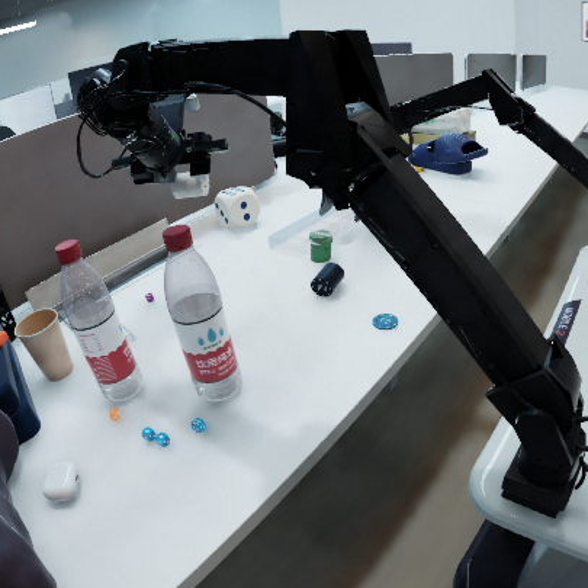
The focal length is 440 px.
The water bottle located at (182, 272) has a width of 6.0 cm.
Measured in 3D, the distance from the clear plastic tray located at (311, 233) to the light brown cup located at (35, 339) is 50.1 cm.
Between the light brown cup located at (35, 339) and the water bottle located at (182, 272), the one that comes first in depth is the water bottle.
